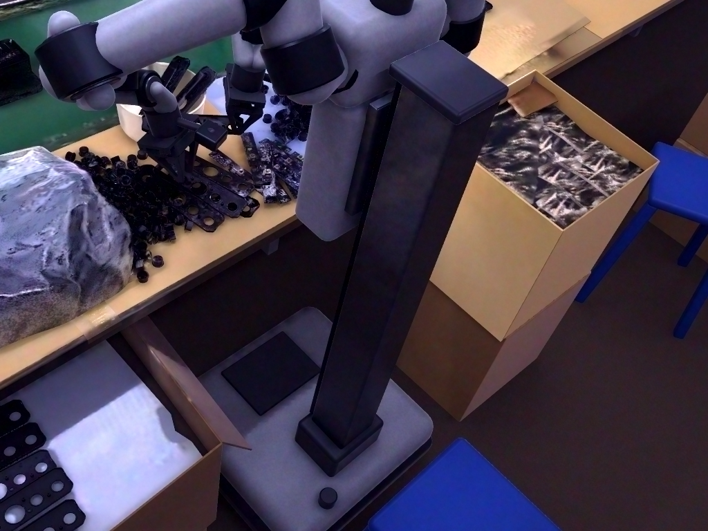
Relative to the camera, is the long dark circuit board at <258, 178> nearer than pixel <541, 498>? -> yes
the depth at the black plate at <209, 212>? -> 1.45 m
Camera-to-pixel <68, 14> range? -> 0.88 m
